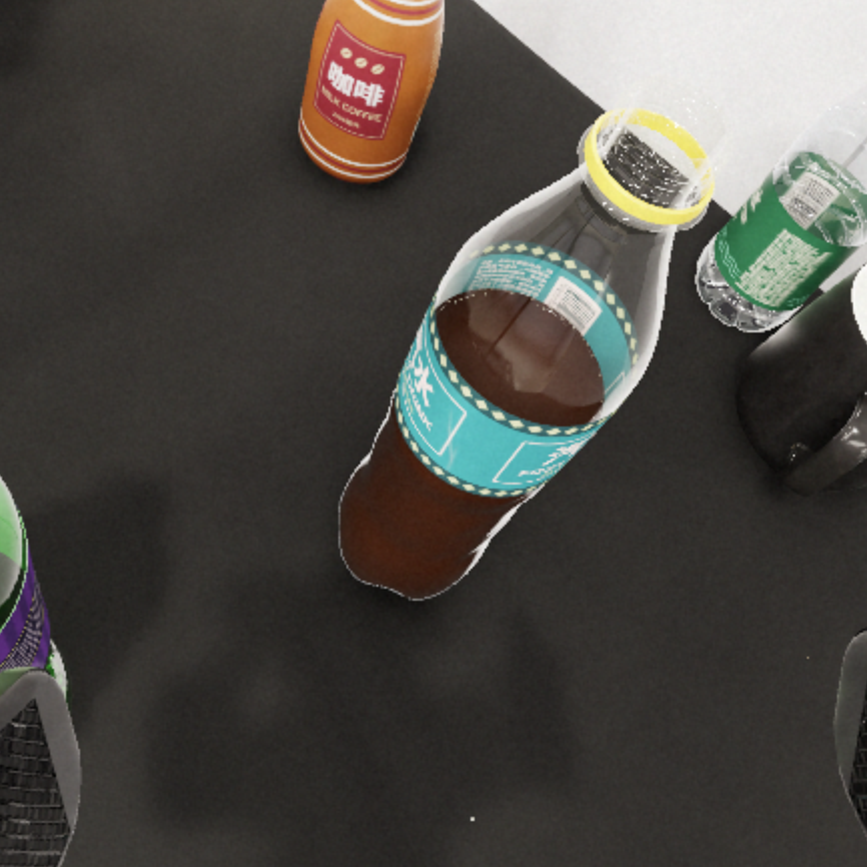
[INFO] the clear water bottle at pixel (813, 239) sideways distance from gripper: right by 18.0 cm
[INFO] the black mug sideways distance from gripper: right by 18.4 cm
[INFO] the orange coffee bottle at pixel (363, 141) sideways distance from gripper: left by 3.9 cm
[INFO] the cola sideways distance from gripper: right by 1.7 cm
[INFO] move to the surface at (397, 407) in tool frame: left by 1.6 cm, down by 1.6 cm, forward by 17.7 cm
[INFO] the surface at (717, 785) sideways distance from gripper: right by 11.7 cm
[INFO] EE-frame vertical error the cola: up by 2.5 cm
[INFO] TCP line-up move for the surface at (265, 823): left by 6.8 cm, down by 17.2 cm
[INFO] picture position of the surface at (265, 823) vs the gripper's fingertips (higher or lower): lower
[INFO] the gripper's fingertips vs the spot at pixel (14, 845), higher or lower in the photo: higher
